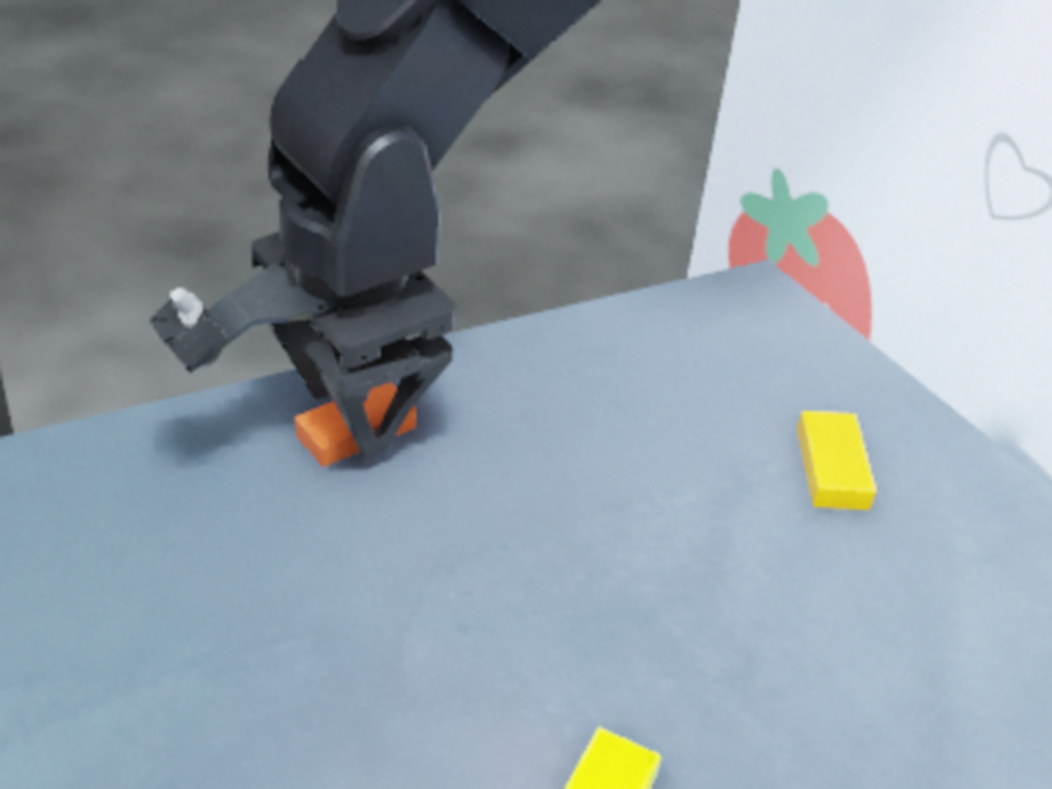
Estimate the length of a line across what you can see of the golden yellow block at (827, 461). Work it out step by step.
Actual span ≈ 3.4 cm
Endpoints: (806, 466), (865, 454)
Span in the image = sqrt((865 - 806)^2 + (466 - 454)^2) = 60 px
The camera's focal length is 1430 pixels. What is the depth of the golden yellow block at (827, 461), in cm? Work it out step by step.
Depth = focal length * actual span / span in the image = 1430 * 3.4 / 60 = 81.0 cm
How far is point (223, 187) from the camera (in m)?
2.306
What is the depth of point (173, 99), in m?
2.510
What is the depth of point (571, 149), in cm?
240.3
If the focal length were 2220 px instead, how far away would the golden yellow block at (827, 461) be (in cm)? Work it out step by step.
Depth = focal length * actual span / span in the image = 2220 * 3.4 / 60 = 125.8 cm
